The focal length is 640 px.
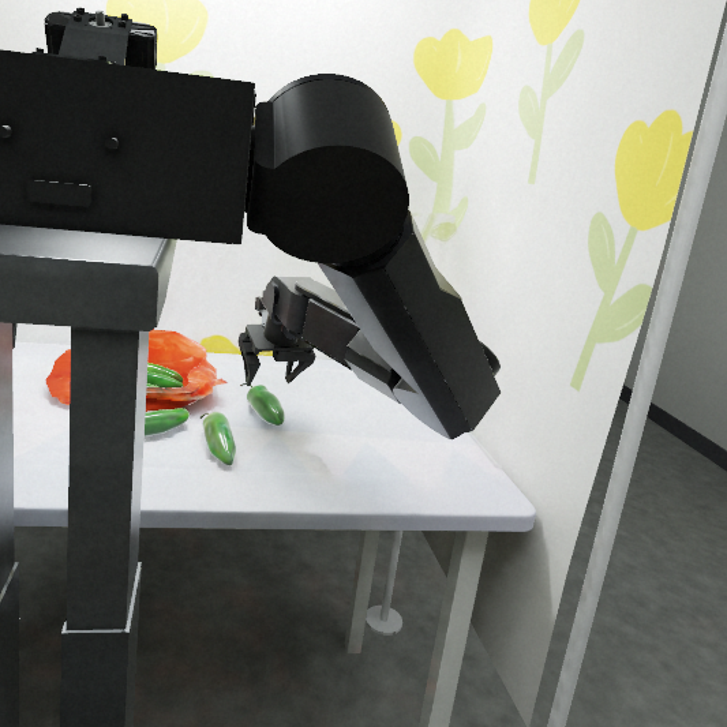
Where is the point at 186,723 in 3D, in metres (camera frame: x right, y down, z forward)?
(-0.383, 0.747, 1.403)

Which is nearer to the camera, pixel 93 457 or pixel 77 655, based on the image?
pixel 93 457

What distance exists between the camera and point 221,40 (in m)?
1.21

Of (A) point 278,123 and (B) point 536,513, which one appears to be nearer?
(A) point 278,123

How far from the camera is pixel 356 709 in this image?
1.51 meters

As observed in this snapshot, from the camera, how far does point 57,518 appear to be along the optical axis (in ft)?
2.60

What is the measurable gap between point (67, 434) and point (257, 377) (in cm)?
41.1

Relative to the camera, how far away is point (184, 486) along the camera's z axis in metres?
0.88

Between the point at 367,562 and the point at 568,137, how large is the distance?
1.05 meters

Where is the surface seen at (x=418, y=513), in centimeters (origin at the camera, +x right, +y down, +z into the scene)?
(6.9, 19.8, 90.8)

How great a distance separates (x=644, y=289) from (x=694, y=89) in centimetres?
22.8

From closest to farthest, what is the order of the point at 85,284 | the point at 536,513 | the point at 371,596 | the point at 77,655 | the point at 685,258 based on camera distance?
the point at 85,284
the point at 77,655
the point at 685,258
the point at 536,513
the point at 371,596

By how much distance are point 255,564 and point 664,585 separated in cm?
127.0

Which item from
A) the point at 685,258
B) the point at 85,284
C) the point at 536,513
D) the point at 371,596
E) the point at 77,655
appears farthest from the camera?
the point at 371,596

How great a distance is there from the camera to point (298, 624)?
5.655 ft

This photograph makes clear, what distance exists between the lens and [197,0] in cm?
117.2

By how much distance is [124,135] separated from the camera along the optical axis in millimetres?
421

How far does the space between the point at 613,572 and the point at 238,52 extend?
189.1 cm

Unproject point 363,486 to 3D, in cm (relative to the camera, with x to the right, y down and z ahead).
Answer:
(-0.6, 17.0, 95.1)

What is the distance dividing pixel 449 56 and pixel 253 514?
3.316 feet

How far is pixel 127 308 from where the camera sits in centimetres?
36.9

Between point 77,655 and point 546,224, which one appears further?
point 546,224

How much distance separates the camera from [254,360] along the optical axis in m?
1.01
